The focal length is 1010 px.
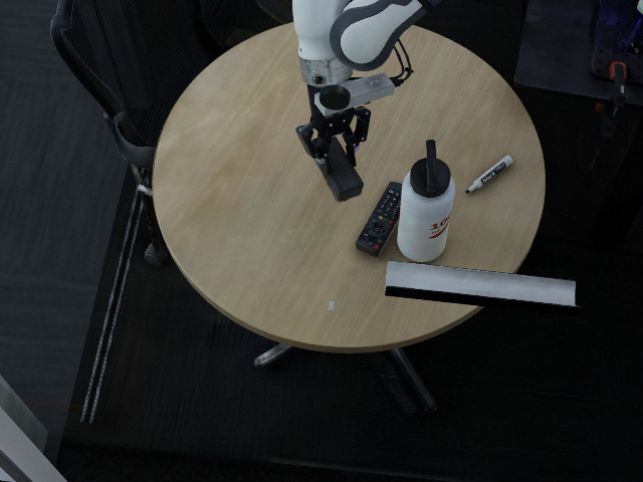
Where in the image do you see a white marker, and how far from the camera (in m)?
[487,177], 1.948 m

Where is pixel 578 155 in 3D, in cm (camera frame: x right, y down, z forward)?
(70.6, -23.6, 278.5)

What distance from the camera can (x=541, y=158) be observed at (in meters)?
1.99

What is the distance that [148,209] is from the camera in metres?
2.41

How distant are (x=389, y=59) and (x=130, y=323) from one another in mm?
975

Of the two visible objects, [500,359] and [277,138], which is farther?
[500,359]

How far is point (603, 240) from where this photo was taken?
2537 mm

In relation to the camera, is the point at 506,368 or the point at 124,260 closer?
the point at 506,368

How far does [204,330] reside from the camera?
255.6cm

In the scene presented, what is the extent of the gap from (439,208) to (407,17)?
33.8 centimetres

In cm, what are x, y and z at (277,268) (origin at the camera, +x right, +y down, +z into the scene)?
(-8.1, 5.1, 188.2)

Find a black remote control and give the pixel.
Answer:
(391, 202)

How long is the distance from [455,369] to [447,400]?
0.275 feet

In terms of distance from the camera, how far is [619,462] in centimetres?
237.6

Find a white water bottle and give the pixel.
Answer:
(415, 242)

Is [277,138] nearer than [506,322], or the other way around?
[277,138]

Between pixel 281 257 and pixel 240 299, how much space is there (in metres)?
0.11

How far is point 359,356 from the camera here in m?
2.51

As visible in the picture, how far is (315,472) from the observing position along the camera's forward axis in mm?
2381

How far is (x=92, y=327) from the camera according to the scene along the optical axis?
256.5 centimetres
